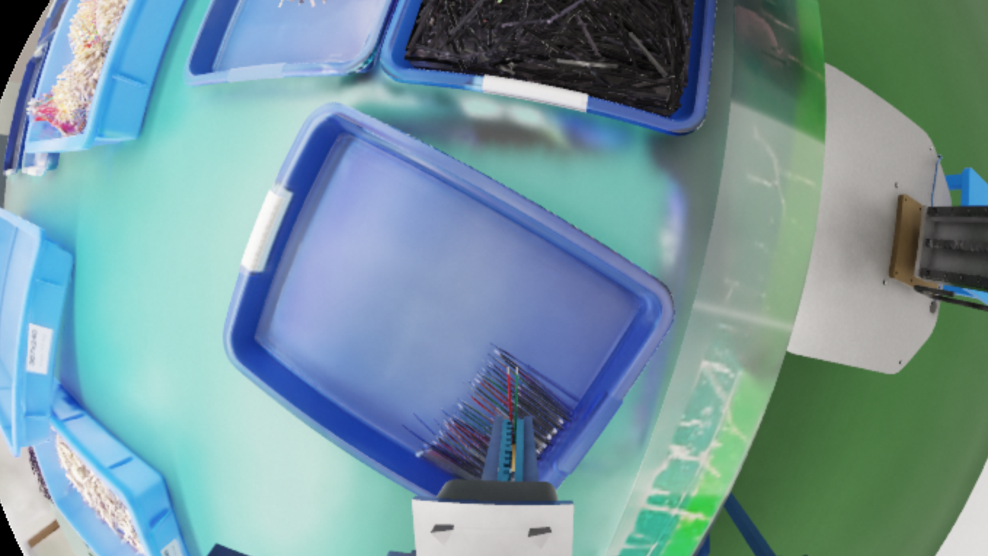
the thin black sleeved wires at (539, 393) lateral side vs the fingertips = right
the blue tray at (338, 243) lateral side vs the fingertips = left
fingertip plane to the blue tray at (338, 243) (cm) = 5.7
remaining stroke from fingertips to the thin black sleeved wires at (539, 393) (cm) = 3.8
